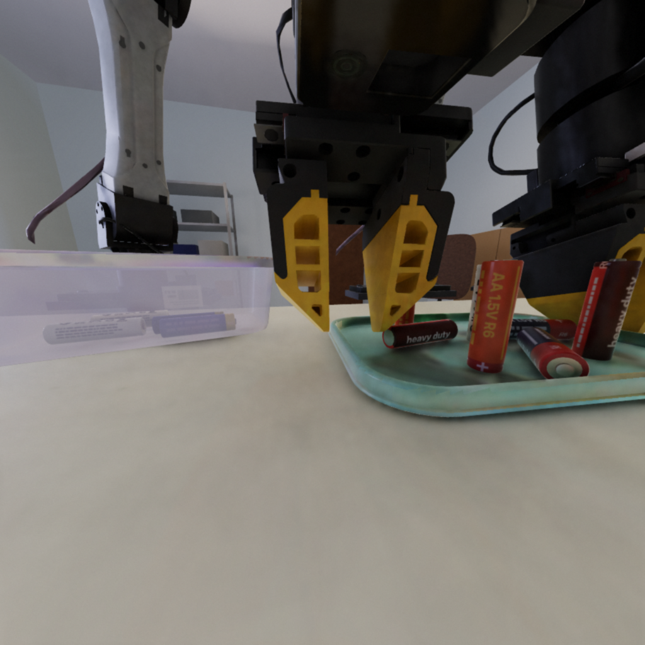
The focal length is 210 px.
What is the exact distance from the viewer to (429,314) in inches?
7.57

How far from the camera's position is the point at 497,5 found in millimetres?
35

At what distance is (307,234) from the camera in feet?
0.363

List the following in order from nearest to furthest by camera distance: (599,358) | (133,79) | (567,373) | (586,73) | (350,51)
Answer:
(350,51) → (567,373) → (599,358) → (586,73) → (133,79)

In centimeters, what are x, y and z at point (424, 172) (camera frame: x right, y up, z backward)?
(4.4, 6.4, -9.1)

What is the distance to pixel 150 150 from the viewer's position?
274mm

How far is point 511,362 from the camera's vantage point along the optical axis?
0.105m

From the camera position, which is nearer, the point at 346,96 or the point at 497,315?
the point at 346,96

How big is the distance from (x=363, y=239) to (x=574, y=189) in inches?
5.16

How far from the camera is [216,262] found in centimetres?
13.2

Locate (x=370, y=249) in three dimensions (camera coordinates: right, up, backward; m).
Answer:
(0.030, 0.046, -0.134)

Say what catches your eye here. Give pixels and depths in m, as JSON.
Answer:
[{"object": "translucent plastic box", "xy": [156, 306], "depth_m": 0.129}, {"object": "battery", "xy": [501, 310], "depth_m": 0.087}]

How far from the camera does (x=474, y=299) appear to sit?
13.1cm

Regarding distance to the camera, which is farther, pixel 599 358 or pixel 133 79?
pixel 133 79

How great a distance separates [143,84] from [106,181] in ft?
0.396

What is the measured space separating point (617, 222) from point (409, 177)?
12.6cm

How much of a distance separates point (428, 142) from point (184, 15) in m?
0.379

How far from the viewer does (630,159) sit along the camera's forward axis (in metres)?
0.116
